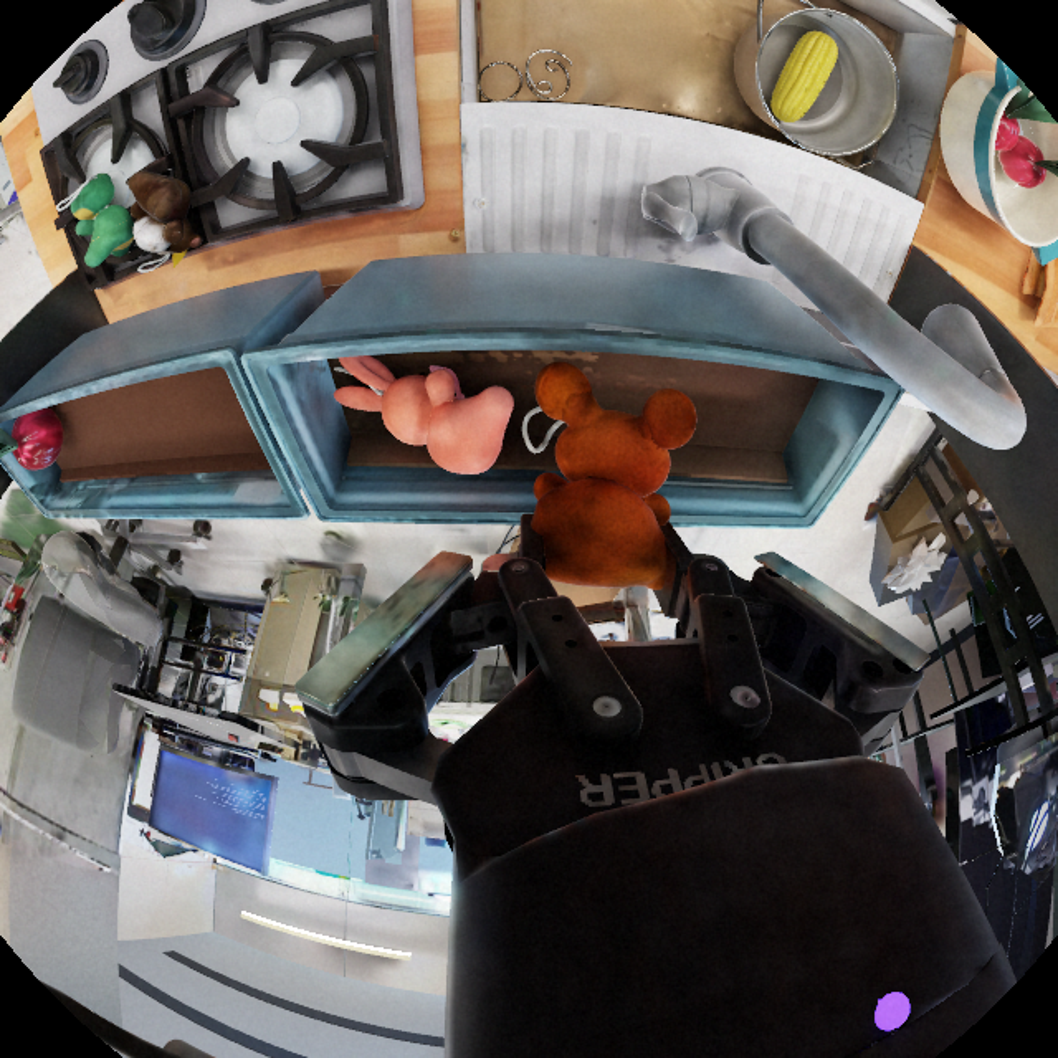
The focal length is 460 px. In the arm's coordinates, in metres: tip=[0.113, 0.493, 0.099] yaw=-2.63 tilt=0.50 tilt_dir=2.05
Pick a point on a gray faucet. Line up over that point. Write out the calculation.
Gray faucet: pixel (759, 204)
Spot straight below the gripper: (580, 410)
Gap right in the picture ≈ 0.089 m
Gap up in the picture ≈ 0.101 m
Picture right, in the arm's axes = (cos(yaw), sin(yaw)) = (cos(-2.63), sin(-2.63)) = (-0.872, -0.490)
Picture up, in the arm's axes = (-sin(yaw), cos(yaw)) = (0.490, -0.872)
Move = gap right * picture right + gap up * picture up = 0.089 * (-0.872, -0.490) + 0.101 * (0.490, -0.872) = (-0.028, -0.132) m
Goal = tip + move = (0.113, 0.493) + (-0.028, -0.132) = (0.085, 0.361) m
Length of the move = sqrt((-0.028)^2 + (-0.132)^2) = 0.135 m
Lined up already (within 0.02 m)? 0.135 >= 0.02, so no
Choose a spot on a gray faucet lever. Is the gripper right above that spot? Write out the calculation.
Gray faucet lever: pixel (685, 205)
Spot straight below the gripper: (580, 410)
Gap right in the picture ≈ 0.050 m
Gap up in the picture ≈ 0.090 m
Picture right, in the arm's axes = (cos(yaw), sin(yaw)) = (cos(-2.63), sin(-2.63)) = (-0.872, -0.490)
Picture up, in the arm's axes = (-sin(yaw), cos(yaw)) = (0.490, -0.872)
Move = gap right * picture right + gap up * picture up = 0.050 * (-0.872, -0.490) + 0.090 * (0.490, -0.872) = (0.001, -0.103) m
Goal = tip + move = (0.113, 0.493) + (0.001, -0.103) = (0.114, 0.390) m
Length of the move = sqrt(0.001^2 + (-0.103)^2) = 0.103 m
Lined up (within 0.02 m)? 0.103 >= 0.02, so no
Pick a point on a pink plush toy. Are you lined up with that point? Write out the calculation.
Pink plush toy: pixel (422, 412)
Spot straight below the gripper: (580, 410)
Gap right in the picture ≈ -0.069 m
Gap up in the picture ≈ 0.018 m
Picture right, in the arm's axes = (cos(yaw), sin(yaw)) = (cos(-2.63), sin(-2.63)) = (-0.872, -0.490)
Picture up, in the arm's axes = (-sin(yaw), cos(yaw)) = (0.490, -0.872)
Move = gap right * picture right + gap up * picture up = -0.069 * (-0.872, -0.490) + 0.018 * (0.490, -0.872) = (0.069, 0.018) m
Goal = tip + move = (0.113, 0.493) + (0.069, 0.018) = (0.182, 0.511) m
Length of the move = sqrt(0.069^2 + 0.018^2) = 0.071 m
Lined up (within 0.02 m)? 0.071 >= 0.02, so no
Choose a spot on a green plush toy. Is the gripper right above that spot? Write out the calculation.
Green plush toy: pixel (111, 232)
Spot straight below the gripper: (580, 410)
Gap right in the picture ≈ -0.294 m
Gap up in the picture ≈ 0.115 m
Picture right, in the arm's axes = (cos(yaw), sin(yaw)) = (cos(-2.63), sin(-2.63)) = (-0.872, -0.490)
Picture up, in the arm's axes = (-sin(yaw), cos(yaw)) = (0.490, -0.872)
Move = gap right * picture right + gap up * picture up = -0.294 * (-0.872, -0.490) + 0.115 * (0.490, -0.872) = (0.313, 0.044) m
Goal = tip + move = (0.113, 0.493) + (0.313, 0.044) = (0.426, 0.537) m
Length of the move = sqrt(0.313^2 + 0.044^2) = 0.316 m
Lined up (within 0.02 m)? 0.316 >= 0.02, so no
